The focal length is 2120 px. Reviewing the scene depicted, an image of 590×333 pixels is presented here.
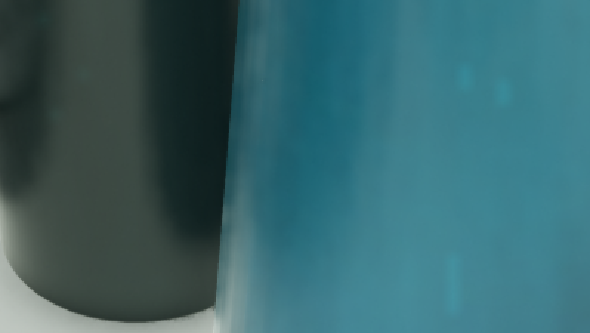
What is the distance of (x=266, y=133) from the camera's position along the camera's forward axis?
269mm

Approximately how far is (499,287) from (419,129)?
0.080 feet

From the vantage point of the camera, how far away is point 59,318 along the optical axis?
1.201 feet

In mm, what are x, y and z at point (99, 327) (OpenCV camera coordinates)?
(-34, 28, 364)

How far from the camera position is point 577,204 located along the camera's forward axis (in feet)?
0.840

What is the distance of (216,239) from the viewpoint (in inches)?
14.00

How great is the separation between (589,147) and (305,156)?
35mm

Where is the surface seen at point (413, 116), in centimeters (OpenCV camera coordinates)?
(1.4, -0.6, 25.0)

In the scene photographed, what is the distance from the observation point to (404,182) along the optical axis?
0.256 meters

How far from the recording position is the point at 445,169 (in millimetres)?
253

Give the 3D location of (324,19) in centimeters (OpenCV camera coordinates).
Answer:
(0.3, -1.7, 25.0)

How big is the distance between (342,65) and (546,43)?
0.025 metres

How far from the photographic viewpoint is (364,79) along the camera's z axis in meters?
0.251

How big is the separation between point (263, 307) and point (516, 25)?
0.062 m

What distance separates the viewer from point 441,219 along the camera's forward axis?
257 millimetres

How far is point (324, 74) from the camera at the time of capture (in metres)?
0.255
